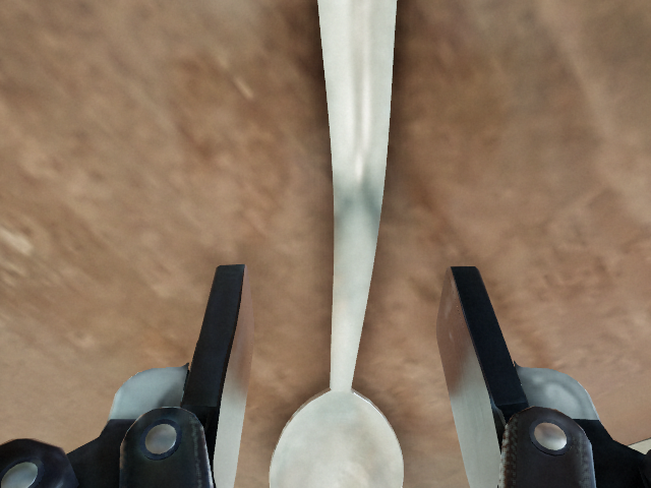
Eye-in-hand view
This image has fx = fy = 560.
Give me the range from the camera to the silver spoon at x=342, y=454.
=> 0.182 m
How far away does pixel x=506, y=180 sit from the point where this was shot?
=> 0.124 m
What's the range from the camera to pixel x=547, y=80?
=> 0.110 m
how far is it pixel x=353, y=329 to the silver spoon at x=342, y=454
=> 0.066 m
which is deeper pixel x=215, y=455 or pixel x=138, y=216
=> pixel x=138, y=216
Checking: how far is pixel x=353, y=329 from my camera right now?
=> 0.137 m
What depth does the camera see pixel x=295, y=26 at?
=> 0.104 m
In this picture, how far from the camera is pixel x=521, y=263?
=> 0.138 m
